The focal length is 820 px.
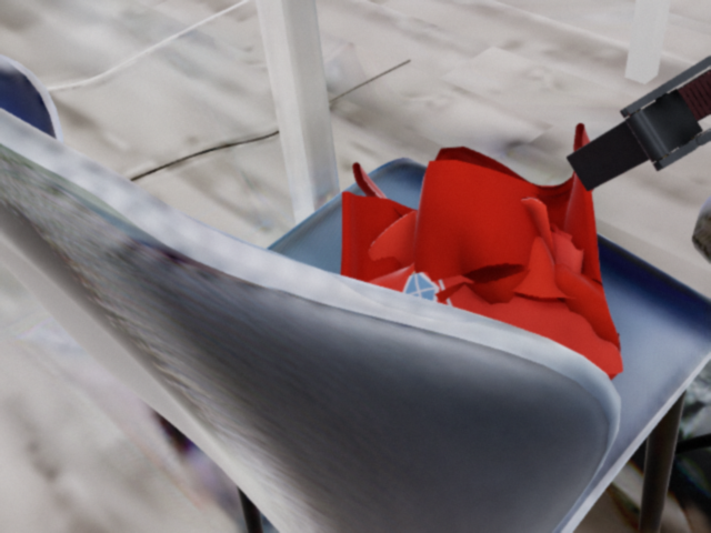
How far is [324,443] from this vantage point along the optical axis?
0.303 m

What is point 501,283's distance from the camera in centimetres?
59.0

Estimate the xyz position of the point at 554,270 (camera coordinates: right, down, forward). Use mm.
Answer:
(148, 3, 609)

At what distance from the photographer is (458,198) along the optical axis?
624mm

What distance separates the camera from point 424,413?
29.1 cm

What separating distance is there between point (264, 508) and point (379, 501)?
13.7cm

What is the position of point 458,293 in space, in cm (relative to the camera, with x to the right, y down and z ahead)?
(7.6, 2.0, 61.2)

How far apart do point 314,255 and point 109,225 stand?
0.549 m

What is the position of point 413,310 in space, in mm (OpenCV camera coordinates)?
(20, 15, 282)

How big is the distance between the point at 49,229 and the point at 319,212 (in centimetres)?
56.6

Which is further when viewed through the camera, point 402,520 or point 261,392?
point 402,520

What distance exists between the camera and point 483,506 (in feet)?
1.100

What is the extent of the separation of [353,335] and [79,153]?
0.334 ft

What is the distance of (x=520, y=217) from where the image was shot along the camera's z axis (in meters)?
0.631

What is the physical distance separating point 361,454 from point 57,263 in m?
0.134

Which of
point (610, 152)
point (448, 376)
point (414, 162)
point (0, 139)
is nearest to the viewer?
point (0, 139)

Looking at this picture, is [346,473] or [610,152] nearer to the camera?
[346,473]

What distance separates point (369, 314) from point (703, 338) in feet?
1.643

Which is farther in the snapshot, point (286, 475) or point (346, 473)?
point (286, 475)

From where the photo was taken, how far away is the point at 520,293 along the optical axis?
0.594 m

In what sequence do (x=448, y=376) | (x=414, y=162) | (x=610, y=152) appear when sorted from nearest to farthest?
(x=448, y=376)
(x=610, y=152)
(x=414, y=162)

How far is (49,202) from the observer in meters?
0.261

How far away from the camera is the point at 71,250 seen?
0.923 feet
